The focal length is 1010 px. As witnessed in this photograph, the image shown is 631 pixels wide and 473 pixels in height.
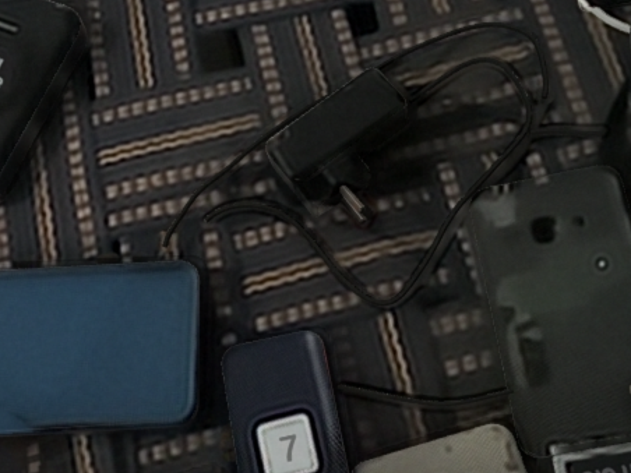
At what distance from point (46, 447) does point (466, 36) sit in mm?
273

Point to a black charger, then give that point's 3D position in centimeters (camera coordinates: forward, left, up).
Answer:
(323,141), at (45.8, -0.4, 4.3)

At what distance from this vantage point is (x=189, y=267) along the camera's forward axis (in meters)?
0.458

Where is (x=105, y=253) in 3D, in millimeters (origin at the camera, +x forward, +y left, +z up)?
(473, 97, -8)

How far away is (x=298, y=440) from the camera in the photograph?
1.392ft

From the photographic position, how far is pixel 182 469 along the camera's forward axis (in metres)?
0.432

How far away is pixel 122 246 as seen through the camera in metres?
0.473

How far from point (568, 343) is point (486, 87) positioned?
13.2 centimetres

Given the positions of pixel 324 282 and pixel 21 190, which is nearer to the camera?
pixel 324 282

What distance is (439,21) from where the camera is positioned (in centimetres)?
49.8

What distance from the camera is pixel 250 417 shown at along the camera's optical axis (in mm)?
430

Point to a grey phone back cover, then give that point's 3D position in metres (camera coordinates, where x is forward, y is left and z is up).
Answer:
(591,302), at (0.427, -0.118, -0.028)

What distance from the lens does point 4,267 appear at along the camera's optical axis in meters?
0.474

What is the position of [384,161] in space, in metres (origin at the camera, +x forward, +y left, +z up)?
(0.473, -0.032, 0.035)

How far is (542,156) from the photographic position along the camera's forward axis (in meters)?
0.460

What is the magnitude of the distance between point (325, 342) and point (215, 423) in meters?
0.059

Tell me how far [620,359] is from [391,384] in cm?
9.7

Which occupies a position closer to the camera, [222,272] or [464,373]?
[464,373]

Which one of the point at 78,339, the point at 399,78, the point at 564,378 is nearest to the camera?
the point at 564,378

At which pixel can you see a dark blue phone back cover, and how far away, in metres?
(285, 395), 0.432 metres
